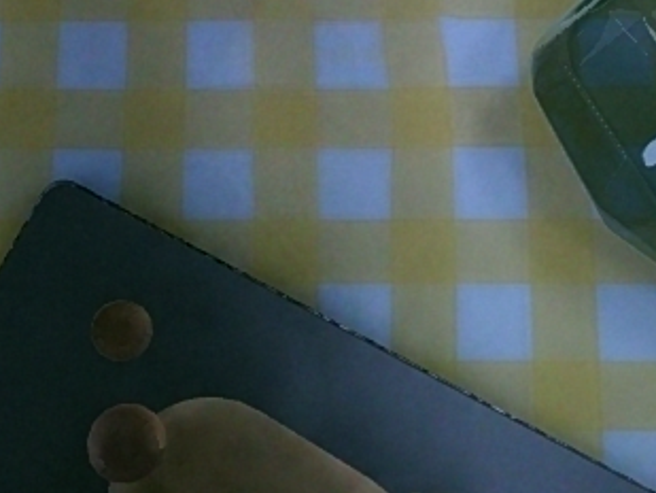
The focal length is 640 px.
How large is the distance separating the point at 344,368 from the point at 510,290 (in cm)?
7.5

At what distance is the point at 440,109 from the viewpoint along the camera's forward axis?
0.266 metres

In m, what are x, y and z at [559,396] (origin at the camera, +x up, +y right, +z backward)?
(-0.057, 0.088, -0.251)

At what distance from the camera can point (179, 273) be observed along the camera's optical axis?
0.773ft

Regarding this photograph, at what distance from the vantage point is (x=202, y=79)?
264 millimetres

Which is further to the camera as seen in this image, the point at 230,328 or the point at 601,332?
the point at 601,332

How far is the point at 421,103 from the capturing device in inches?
10.47

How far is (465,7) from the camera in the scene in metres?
0.272

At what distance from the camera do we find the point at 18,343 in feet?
0.755

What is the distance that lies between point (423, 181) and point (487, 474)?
0.113m

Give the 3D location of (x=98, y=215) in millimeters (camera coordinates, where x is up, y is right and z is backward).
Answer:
(12, -87, -238)

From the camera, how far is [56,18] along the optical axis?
26.6cm

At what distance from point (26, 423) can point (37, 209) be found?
79 mm

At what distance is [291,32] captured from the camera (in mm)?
268

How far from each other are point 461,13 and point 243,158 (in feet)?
0.359

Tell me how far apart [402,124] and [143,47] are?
0.370 feet

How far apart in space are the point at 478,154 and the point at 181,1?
0.458ft

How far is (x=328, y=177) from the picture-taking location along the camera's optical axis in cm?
26.0

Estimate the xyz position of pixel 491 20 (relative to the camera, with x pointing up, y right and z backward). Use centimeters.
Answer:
(9.4, 6.7, -27.2)
